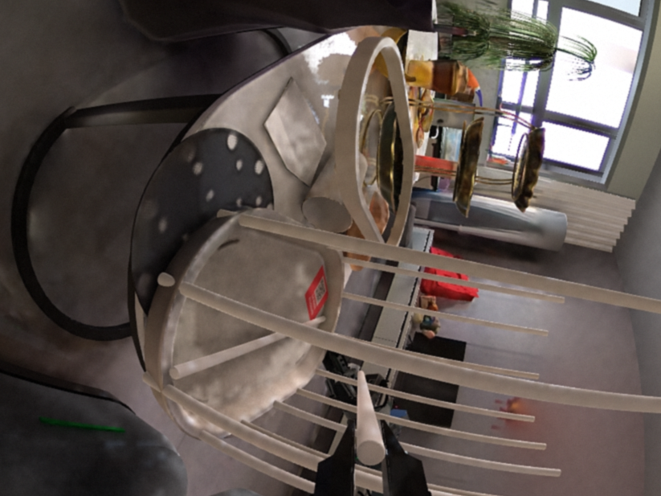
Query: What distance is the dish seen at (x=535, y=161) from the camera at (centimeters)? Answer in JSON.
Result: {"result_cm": 55.2}
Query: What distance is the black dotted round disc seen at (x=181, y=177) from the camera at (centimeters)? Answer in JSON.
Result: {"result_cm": 24.1}
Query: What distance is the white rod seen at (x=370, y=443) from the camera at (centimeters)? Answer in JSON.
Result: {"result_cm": 10.0}
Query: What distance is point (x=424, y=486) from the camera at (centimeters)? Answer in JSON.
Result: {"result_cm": 8.3}
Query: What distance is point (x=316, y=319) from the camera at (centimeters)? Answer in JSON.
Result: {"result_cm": 56.1}
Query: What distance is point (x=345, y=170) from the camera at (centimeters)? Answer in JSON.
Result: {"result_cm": 35.4}
